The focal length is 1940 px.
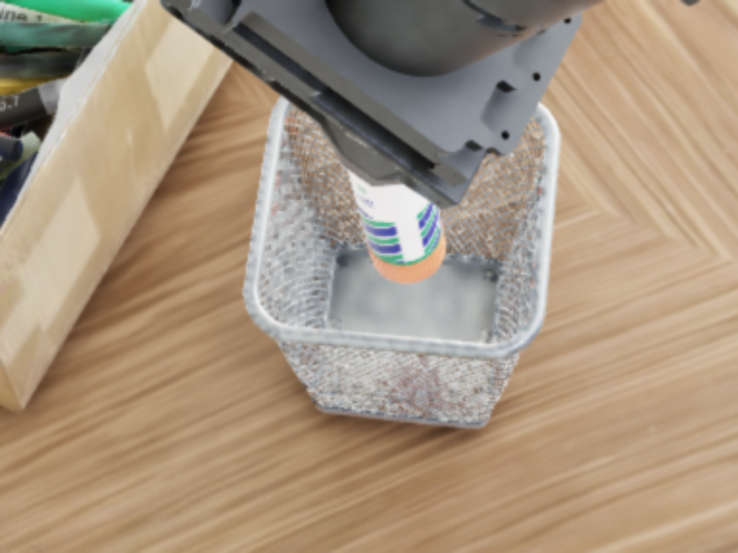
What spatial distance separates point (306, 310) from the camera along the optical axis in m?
0.73

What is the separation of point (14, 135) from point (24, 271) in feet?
0.32

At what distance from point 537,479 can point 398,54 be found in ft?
0.90

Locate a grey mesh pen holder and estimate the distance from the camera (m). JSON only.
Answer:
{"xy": [456, 321], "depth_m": 0.755}

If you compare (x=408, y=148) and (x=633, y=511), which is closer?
(x=408, y=148)

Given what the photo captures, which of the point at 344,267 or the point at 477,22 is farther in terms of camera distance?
the point at 344,267

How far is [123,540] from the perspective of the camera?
2.384ft

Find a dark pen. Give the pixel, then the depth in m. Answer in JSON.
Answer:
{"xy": [10, 70], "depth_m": 0.761}

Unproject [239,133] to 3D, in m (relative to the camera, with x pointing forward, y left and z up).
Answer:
(0.795, 0.053, 0.059)

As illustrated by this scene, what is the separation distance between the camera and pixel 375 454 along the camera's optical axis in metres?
0.74

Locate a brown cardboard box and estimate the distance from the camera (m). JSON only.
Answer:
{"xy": [70, 223], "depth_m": 0.713}

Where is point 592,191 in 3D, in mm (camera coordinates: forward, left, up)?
(777, -90, 34)

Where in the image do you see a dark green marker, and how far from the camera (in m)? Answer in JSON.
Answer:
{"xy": [79, 33], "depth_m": 0.743}

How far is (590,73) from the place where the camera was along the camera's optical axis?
799mm

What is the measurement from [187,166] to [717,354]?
0.739 ft

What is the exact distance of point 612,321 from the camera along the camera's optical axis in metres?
0.75

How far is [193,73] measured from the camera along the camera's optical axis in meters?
0.77

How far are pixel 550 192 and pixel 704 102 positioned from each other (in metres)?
0.16

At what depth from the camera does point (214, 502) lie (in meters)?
0.73

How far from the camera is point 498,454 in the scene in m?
0.73
